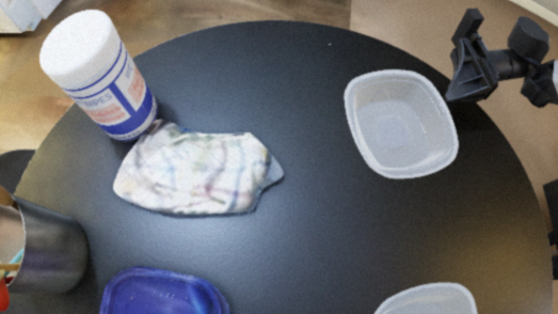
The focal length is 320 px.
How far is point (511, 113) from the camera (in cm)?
134.4
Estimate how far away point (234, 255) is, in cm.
44.1
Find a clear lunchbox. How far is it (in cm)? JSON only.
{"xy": [405, 113], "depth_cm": 50.5}
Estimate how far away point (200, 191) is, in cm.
45.2
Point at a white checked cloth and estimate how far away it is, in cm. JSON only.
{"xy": [174, 184], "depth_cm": 44.2}
